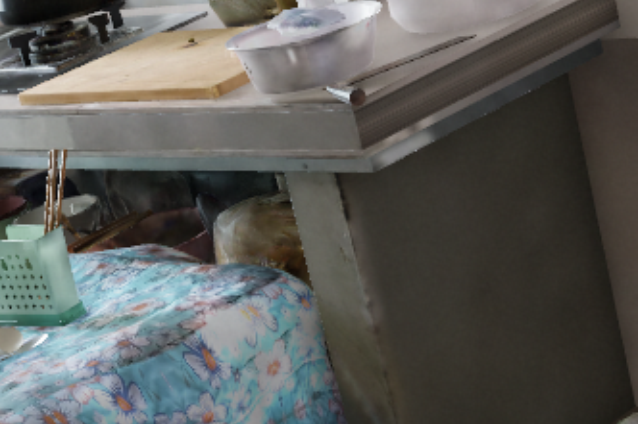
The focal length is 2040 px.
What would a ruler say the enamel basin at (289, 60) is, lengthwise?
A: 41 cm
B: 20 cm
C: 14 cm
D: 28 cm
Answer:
B
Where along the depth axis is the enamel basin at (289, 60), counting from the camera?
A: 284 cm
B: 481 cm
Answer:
A
